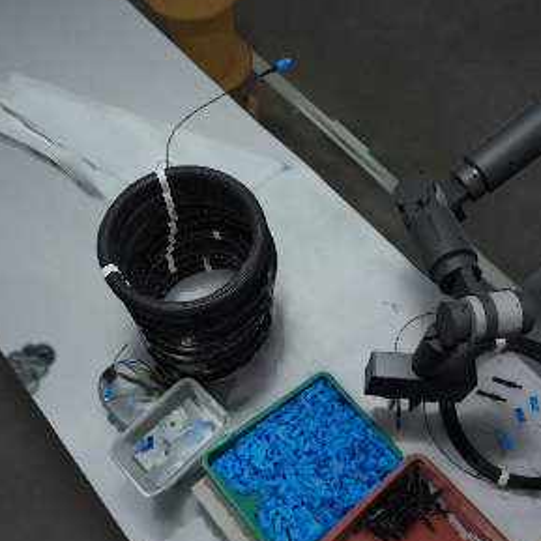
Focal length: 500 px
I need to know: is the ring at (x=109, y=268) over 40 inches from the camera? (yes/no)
no
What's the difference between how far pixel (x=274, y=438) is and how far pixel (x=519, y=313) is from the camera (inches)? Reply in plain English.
It's 9.0 inches farther away.
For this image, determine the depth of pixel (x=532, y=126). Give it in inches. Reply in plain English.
Approximately 31.6 inches.
